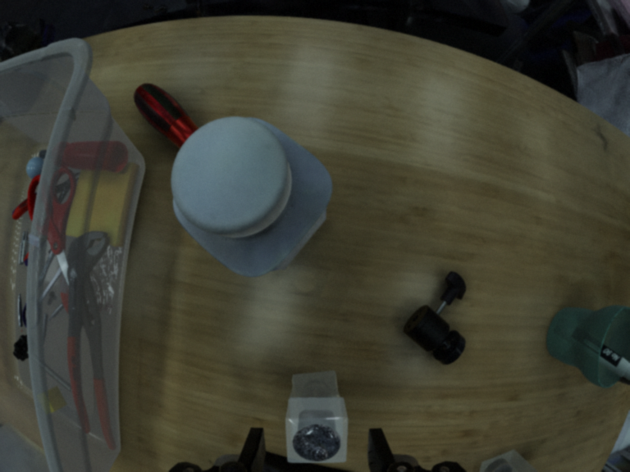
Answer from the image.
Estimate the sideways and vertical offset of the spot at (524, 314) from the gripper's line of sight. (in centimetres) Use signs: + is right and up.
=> (20.4, 4.8)
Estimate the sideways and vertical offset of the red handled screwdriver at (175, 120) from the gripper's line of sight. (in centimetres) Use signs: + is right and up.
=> (-11.6, 21.9)
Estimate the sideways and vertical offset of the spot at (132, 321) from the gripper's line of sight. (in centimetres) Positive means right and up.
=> (-17.1, 4.5)
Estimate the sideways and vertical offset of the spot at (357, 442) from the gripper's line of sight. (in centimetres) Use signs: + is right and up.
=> (3.8, -6.5)
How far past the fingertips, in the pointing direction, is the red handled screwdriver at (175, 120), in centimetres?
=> 5.2
